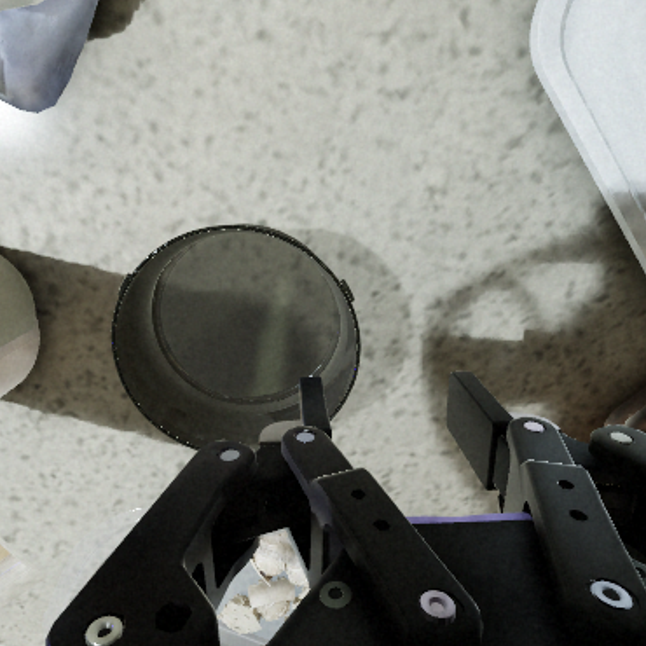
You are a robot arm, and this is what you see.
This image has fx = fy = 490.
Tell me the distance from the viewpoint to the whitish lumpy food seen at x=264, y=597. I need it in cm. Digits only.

30.0

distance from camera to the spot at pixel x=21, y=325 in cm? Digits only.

23.3

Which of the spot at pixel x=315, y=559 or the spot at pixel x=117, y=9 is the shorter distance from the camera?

spot at pixel x=315, y=559

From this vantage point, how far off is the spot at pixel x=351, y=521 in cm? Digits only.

8.6

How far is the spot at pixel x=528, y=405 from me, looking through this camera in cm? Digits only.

28.3

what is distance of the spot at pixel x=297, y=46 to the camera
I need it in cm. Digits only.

22.1

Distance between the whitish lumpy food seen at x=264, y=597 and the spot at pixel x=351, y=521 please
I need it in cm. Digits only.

25.6

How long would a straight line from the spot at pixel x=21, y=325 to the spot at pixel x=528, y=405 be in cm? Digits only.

27.1

